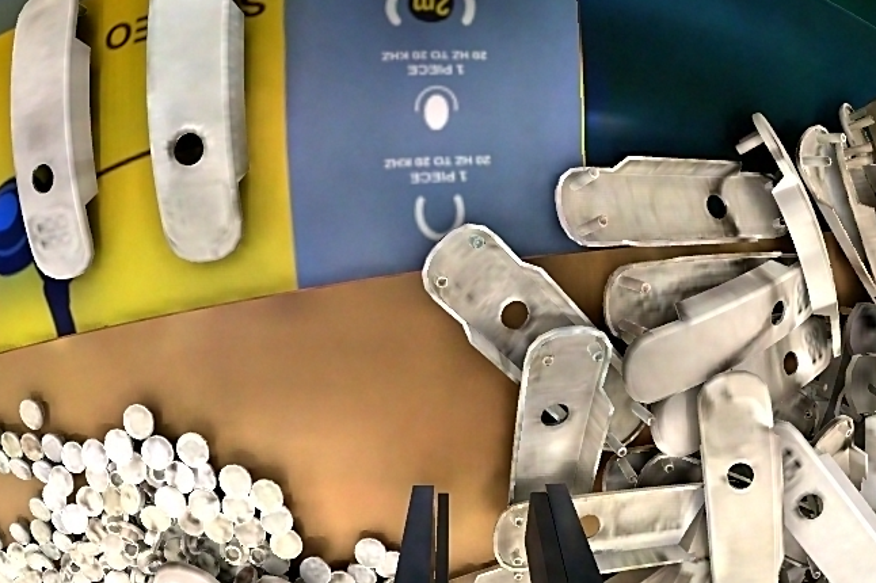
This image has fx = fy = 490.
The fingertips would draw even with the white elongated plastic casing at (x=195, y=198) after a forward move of 4.8 cm.
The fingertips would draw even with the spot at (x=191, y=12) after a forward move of 4.8 cm.
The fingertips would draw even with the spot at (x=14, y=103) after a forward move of 3.8 cm.
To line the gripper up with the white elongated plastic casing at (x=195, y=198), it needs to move 7.5 cm left.
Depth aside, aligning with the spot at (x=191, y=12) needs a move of 7.4 cm left and 11.1 cm up.
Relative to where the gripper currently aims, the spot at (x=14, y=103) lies 13.5 cm left and 10.0 cm up.
